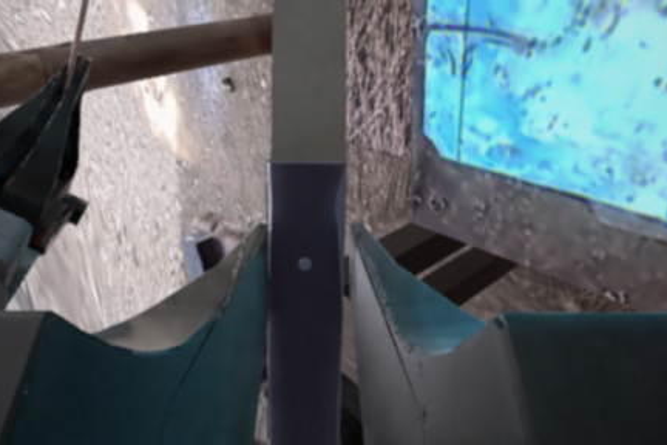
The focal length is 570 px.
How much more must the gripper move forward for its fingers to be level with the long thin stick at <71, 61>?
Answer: Approximately 18.5 cm.
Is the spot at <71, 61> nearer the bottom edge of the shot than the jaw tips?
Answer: No.
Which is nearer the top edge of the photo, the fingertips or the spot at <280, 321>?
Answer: The fingertips.
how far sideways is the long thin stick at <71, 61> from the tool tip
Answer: Left: 14.4 cm.
